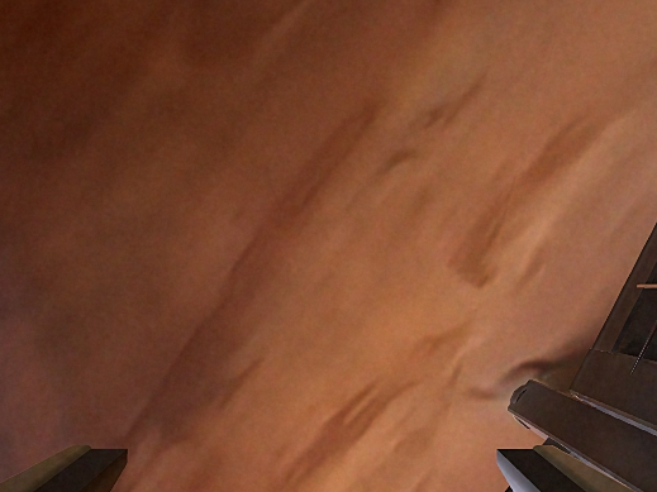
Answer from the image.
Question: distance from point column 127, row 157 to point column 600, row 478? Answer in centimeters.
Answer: 39.3 centimeters.

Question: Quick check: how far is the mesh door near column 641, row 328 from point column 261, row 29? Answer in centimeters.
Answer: 29.3 centimeters.

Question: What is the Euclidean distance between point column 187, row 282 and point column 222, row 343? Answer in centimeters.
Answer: 4.4 centimeters.

